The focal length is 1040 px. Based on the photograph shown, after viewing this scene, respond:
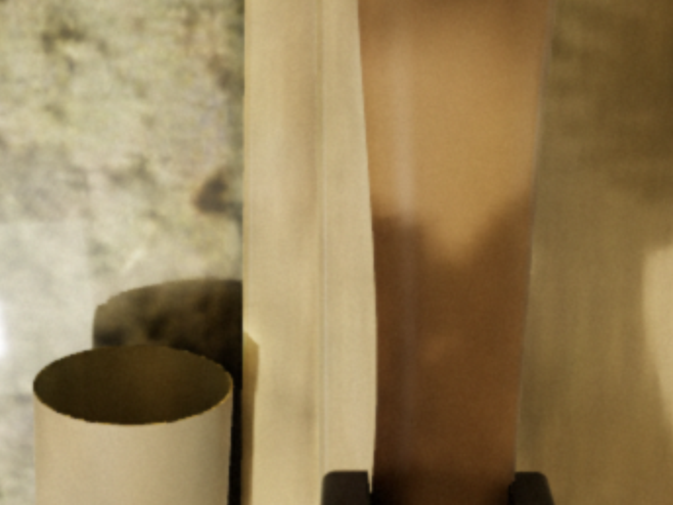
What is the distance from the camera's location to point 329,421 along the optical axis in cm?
25.1

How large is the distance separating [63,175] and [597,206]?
0.134 m

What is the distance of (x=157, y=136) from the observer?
265 millimetres

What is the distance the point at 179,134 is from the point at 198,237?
0.090 feet

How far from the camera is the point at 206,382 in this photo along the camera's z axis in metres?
0.277

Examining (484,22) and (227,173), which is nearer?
(484,22)

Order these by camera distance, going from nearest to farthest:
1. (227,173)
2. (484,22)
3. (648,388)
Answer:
(484,22) < (648,388) < (227,173)

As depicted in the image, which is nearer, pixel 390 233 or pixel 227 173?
pixel 390 233

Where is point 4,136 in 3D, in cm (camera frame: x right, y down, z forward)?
(-8.3, -2.9, 26.6)

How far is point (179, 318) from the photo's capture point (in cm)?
27.9

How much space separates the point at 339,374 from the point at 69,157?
0.089 m

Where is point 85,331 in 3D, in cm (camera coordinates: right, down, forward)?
(-6.7, 2.1, 28.1)

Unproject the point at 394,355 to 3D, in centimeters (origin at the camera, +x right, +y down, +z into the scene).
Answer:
(0.9, 1.5, 15.2)

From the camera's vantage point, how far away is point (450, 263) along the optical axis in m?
0.147

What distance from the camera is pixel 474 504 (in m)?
0.158

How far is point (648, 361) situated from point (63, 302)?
151mm

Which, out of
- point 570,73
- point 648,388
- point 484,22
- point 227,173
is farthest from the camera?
point 227,173

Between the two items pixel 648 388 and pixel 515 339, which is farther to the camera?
pixel 648 388

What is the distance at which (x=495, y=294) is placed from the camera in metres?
0.148

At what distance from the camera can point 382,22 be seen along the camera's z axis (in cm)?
13.9

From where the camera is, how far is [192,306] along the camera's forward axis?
278 mm

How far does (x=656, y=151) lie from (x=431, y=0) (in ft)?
0.364
